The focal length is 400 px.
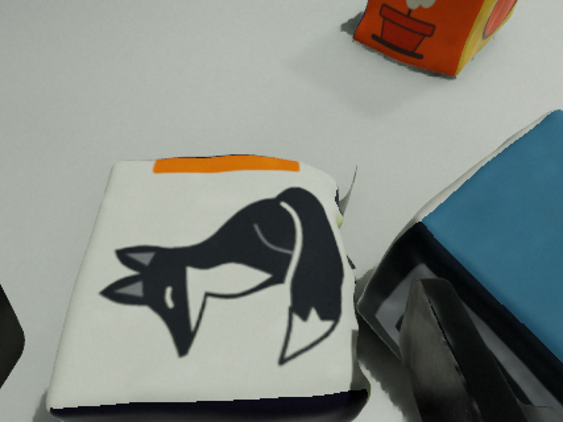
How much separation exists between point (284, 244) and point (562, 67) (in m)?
0.282

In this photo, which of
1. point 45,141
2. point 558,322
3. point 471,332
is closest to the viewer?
point 471,332

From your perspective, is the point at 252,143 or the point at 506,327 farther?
the point at 252,143

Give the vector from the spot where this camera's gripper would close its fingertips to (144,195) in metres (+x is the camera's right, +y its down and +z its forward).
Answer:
(-0.025, -0.019, 0.023)

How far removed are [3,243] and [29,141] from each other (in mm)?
70

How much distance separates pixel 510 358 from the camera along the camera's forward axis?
0.365 ft

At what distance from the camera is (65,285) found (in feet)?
0.619

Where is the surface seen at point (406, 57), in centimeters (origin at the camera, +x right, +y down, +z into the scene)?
(8.5, -10.5, 27.8)

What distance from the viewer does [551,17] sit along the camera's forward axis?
32.0 centimetres

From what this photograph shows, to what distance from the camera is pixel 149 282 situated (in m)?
0.105

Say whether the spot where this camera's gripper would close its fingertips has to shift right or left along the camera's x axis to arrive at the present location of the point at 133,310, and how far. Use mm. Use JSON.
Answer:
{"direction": "left", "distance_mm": 21}

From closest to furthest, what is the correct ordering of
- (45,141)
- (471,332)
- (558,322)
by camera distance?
1. (471,332)
2. (558,322)
3. (45,141)

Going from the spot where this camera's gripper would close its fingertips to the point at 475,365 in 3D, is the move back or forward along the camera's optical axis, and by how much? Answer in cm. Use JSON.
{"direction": "back", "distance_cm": 3.5}

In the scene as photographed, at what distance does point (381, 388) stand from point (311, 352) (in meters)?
0.089

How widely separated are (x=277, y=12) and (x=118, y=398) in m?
0.303

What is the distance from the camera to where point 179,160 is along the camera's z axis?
5.12 inches

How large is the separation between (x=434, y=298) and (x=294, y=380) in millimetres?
39

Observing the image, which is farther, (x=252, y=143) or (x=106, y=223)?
(x=252, y=143)

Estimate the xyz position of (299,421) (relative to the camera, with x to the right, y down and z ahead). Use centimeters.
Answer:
(0.4, 5.1, 9.8)

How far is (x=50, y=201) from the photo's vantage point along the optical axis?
0.214m

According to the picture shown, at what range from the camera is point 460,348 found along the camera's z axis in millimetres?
65

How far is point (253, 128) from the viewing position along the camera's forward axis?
248mm

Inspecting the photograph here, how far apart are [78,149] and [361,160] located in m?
0.167

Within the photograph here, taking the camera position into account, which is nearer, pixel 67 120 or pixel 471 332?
pixel 471 332

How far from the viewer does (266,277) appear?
10.7 cm

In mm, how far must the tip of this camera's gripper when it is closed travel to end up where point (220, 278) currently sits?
10

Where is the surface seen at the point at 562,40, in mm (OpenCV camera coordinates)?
(207, -126, 304)
